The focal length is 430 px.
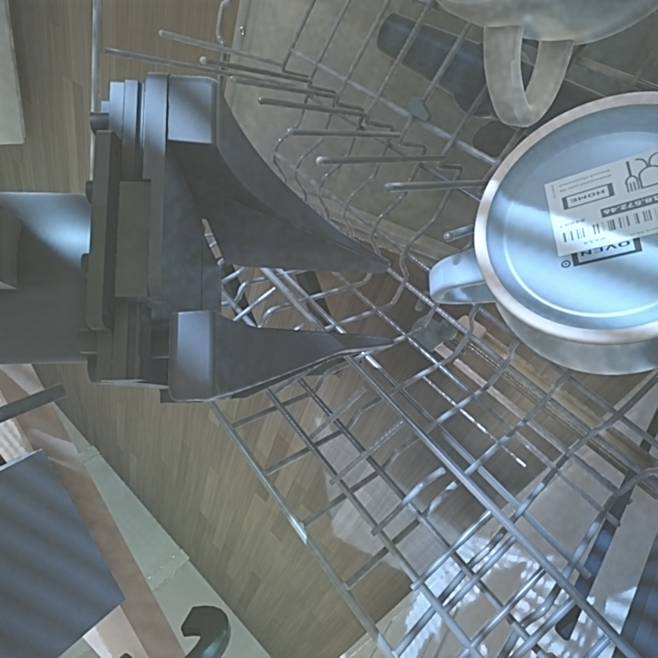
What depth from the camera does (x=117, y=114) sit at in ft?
0.37

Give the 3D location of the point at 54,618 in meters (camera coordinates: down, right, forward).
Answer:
(0.213, -0.202, 0.316)

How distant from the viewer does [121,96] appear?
0.376 feet

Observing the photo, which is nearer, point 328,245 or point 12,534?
point 328,245

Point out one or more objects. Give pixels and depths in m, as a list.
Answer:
- dishwasher rack (453, 73): 0.267 m

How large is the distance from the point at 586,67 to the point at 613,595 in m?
0.41

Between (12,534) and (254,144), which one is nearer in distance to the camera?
(12,534)

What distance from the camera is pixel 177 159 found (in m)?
0.12

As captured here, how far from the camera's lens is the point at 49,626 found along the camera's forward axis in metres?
0.31

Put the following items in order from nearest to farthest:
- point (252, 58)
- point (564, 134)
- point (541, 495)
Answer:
1. point (564, 134)
2. point (252, 58)
3. point (541, 495)

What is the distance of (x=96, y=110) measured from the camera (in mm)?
288

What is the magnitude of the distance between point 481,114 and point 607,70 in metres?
0.08

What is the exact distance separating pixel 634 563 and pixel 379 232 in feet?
1.18

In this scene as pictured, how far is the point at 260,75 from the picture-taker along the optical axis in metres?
0.41

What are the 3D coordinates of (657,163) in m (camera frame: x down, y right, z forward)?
(-0.048, 0.095, 0.124)

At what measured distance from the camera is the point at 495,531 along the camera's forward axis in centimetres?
86.4

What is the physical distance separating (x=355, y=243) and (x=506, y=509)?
2.907ft

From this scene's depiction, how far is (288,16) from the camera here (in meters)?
0.38
